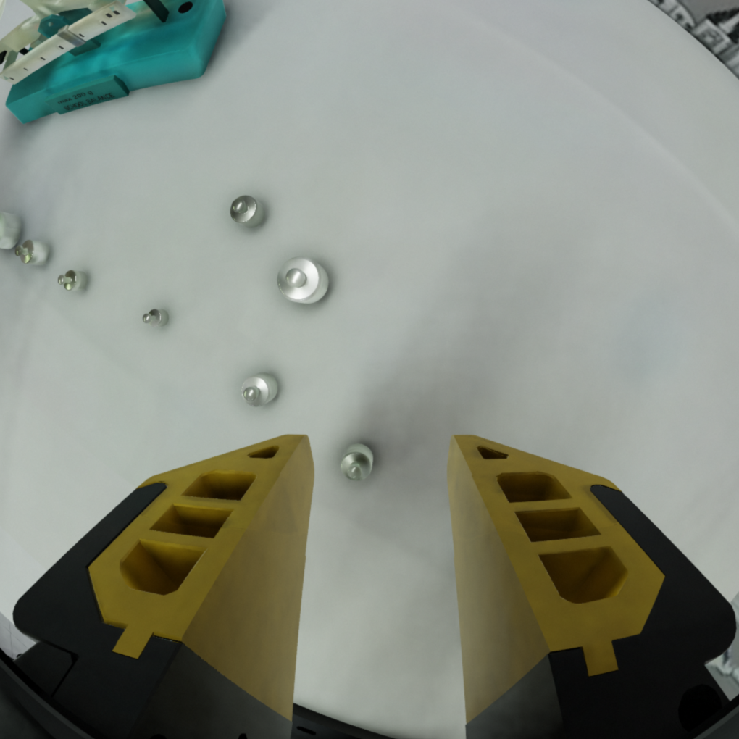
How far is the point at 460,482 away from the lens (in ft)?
0.268

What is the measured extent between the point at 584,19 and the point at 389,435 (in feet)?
0.871

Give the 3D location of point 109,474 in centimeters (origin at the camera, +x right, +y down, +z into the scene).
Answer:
(-15.7, 6.1, 21.3)

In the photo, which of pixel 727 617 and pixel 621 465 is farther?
pixel 621 465

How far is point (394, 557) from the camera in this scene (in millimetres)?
207

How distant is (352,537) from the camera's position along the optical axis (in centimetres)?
20.7

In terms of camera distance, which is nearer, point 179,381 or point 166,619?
point 166,619

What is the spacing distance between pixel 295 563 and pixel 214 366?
0.141 metres

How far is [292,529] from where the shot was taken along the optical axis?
79 millimetres

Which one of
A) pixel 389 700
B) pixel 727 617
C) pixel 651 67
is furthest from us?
pixel 389 700

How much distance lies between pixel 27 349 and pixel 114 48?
189 mm

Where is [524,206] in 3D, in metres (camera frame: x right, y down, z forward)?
(0.073, -0.079, 0.181)

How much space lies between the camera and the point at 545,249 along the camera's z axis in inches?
7.21

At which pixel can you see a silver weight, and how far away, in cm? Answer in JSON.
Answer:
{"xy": [295, 283], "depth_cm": 16.6}

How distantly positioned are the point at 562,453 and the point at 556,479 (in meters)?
0.145

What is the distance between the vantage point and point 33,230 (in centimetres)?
19.8

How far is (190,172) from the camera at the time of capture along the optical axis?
189 millimetres

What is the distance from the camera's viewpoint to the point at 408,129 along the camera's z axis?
180 mm
